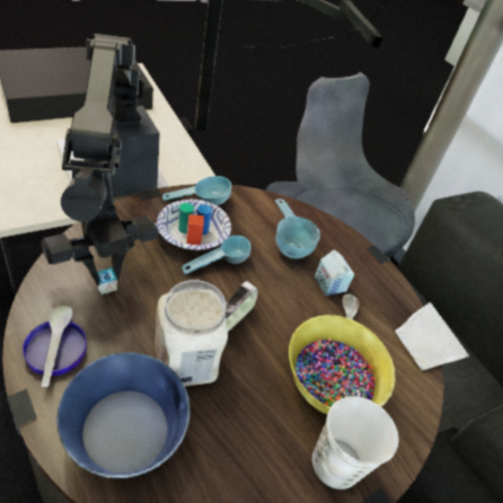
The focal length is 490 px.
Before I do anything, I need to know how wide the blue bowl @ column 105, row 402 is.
17 centimetres.

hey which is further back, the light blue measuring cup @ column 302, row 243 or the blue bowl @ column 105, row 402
The light blue measuring cup.

